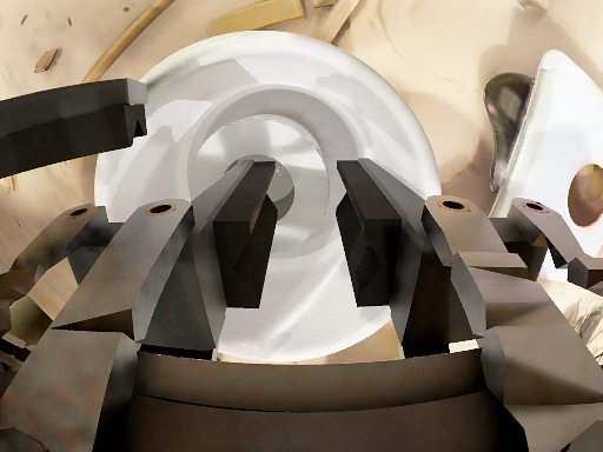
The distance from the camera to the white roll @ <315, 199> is 111 mm.
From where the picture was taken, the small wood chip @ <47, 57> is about 105 mm away.
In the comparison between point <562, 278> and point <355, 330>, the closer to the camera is point <355, 330>.
